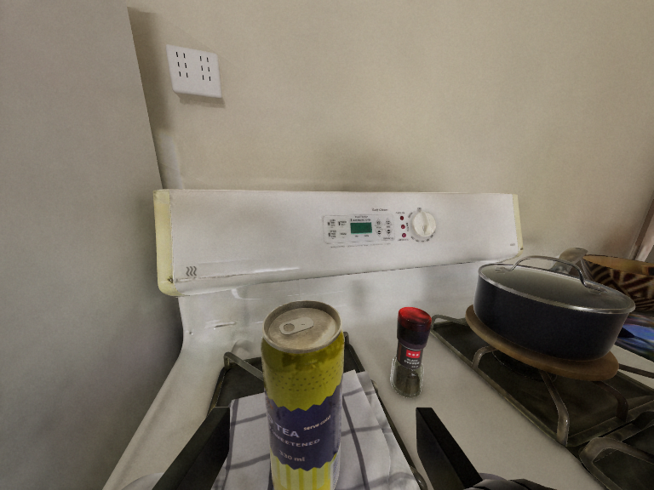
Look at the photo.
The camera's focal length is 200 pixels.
1. What's the distance from my viewpoint to the spice jar @ (413, 369)?
About 10.5 in.
2. closer to camera: the glass saucepan lid @ (501, 275) or the burner grate @ (592, 448)?
The burner grate.
3. Is it the case that the can @ (305, 395) is closer to the camera than the black saucepan @ (565, 325)? (Y/N)
Y.
4. Next, the distance between the black saucepan @ (565, 325) and the spice jar @ (413, 369).
About 8.1 in.
5. Between the point at (453, 458) and the point at (514, 403), which is nearer the lens?
The point at (453, 458).
6. Need the closer of the point at (210, 459) and the point at (315, 483) to the camera.
The point at (210, 459).
7. The point at (370, 393) is how far from the camera?
About 9.5 in.
8. Estimate the distance between the camera and the point at (576, 351).
About 10.4 in.
